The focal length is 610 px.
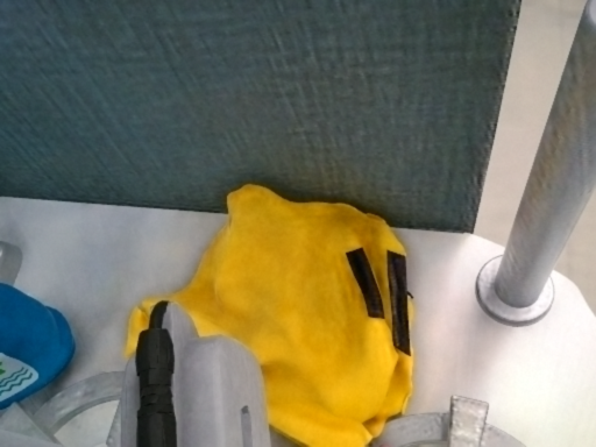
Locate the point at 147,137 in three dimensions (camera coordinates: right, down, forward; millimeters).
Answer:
(-81, -46, 331)

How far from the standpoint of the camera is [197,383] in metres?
0.19

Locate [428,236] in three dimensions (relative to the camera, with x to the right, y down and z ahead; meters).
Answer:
(0.078, 0.008, 0.368)

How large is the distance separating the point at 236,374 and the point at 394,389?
0.440ft

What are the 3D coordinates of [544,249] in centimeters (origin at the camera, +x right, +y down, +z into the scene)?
(10.8, 1.2, 27.0)

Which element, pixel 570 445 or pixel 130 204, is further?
pixel 130 204

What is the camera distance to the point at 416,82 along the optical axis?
25.9cm

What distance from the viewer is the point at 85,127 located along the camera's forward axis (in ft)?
1.09

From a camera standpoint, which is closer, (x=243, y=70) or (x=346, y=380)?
(x=243, y=70)

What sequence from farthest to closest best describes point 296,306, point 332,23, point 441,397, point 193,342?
point 441,397 > point 296,306 > point 332,23 > point 193,342

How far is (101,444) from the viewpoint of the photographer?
325mm

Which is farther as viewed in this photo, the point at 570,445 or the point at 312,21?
the point at 570,445

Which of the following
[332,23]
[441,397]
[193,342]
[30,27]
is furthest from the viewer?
[441,397]

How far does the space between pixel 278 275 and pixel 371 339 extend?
0.06 metres

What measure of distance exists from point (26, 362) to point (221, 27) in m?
0.20

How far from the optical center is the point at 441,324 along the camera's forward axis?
13.45 inches

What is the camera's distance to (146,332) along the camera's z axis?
7.30 inches

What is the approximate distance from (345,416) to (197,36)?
18.9cm

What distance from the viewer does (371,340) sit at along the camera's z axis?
32.4cm

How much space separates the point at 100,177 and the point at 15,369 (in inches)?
4.88

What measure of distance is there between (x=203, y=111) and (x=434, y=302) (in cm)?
16.6

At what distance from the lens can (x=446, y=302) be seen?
1.139ft

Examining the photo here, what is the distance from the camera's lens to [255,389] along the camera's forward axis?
9.39 inches
